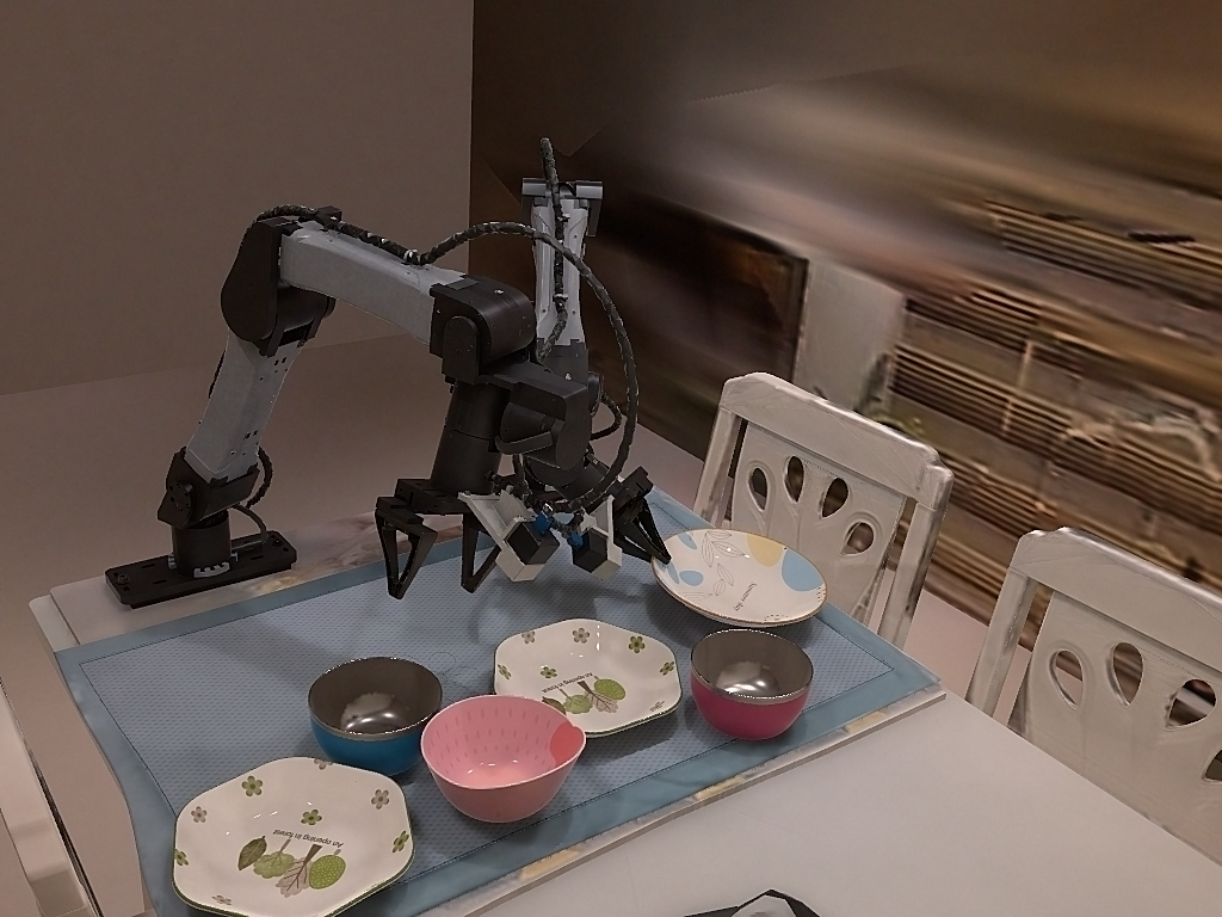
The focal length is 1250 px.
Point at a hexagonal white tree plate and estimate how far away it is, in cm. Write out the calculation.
Pixel: (296, 813)
Endpoints: (174, 837), (412, 837)
Size in pixels = 412 − 174 = 238 px
True size ≈ 18.7 cm
Distance from the camera = focal length × true size ÷ size in pixels = 1250 × 18.7 ÷ 238 = 98.2 cm
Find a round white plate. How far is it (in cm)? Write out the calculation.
Pixel: (794, 592)
Endpoints: (651, 560), (826, 595)
Size in pixels = √((826 − 651)² + (595 − 560)²) = 178 px
True size ≈ 19.8 cm
Distance from the camera = focal length × true size ÷ size in pixels = 1250 × 19.8 ÷ 178 = 139.0 cm
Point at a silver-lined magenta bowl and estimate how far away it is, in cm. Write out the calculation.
Pixel: (748, 700)
Endpoints: (689, 676), (808, 693)
Size in pixels = √((808 − 689)² + (693 − 676)²) = 120 px
True size ≈ 11.4 cm
Distance from the camera = focal length × true size ÷ size in pixels = 1250 × 11.4 ÷ 120 = 118.8 cm
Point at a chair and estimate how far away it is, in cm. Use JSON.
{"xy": [775, 422], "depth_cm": 164.3}
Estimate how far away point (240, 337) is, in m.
1.183
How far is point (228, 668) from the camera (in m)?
1.250
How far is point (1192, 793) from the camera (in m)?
1.215
